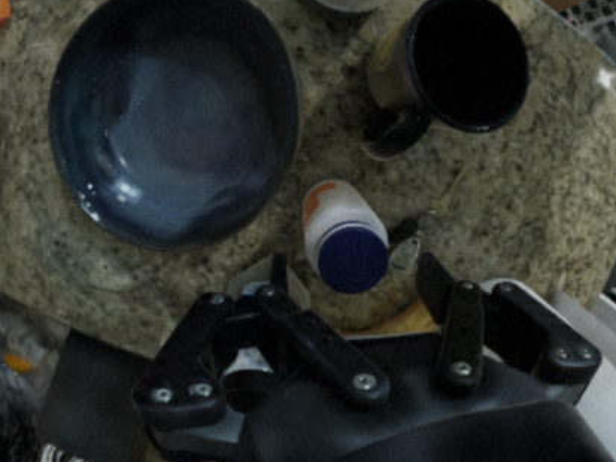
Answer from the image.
(1) what depth is the dark glazed bowl seen at (151, 108) at
Solution: 22.8cm.
(2) Distance of point (17, 239) from the lens?
Solution: 27.2cm.
(3) Please identify which of point (482, 143) and point (76, 325) is nearest the camera.
Solution: Point (482, 143).
